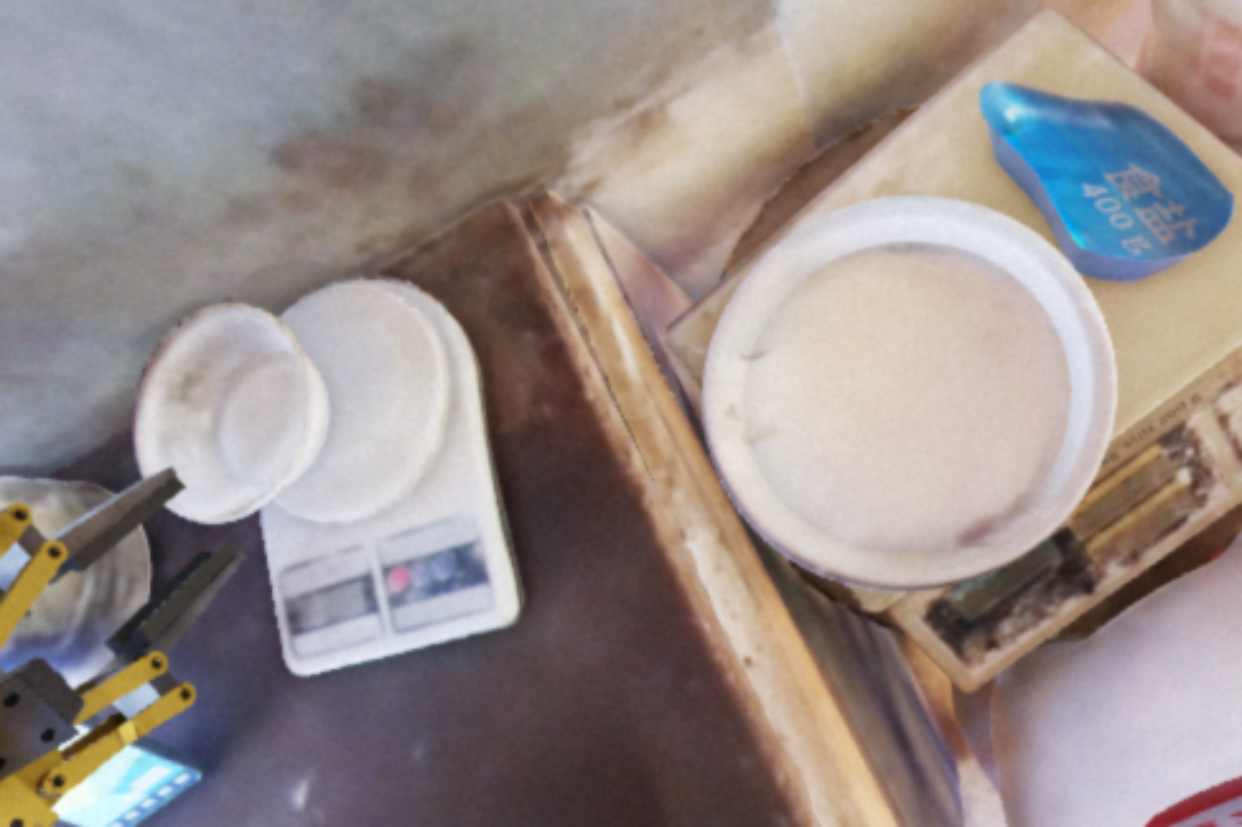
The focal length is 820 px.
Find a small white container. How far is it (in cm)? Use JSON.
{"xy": [232, 421], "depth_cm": 48.6}
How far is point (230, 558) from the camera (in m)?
0.40
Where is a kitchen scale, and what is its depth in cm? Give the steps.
Pixel: (436, 548)
Opposite edges: (338, 280), (408, 650)
Size in the image = sqrt((408 - 338)^2 + (650 - 280)^2) = 377 px
Actual size: about 21.8 cm
Distance = focal length * actual size / size in the image = 820 * 21.8 / 377 = 47.4 cm
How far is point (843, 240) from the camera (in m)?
0.45
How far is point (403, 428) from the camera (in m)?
0.46
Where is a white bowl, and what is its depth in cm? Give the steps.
Pixel: (912, 357)
Opposite edges: (764, 539), (1054, 249)
Size in the image = sqrt((1054 - 764)^2 + (539 - 249)^2) = 410 px
Actual size: about 20.3 cm
Distance = focal length * actual size / size in the image = 820 * 20.3 / 410 = 40.6 cm
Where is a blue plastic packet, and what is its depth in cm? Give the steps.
Pixel: (1123, 204)
Opposite edges: (1054, 94), (1176, 264)
Size in the image = sqrt((1176 - 1054)^2 + (264 - 94)^2) = 209 px
Actual size: about 11.0 cm
Distance = focal length * actual size / size in the image = 820 * 11.0 / 209 = 43.2 cm
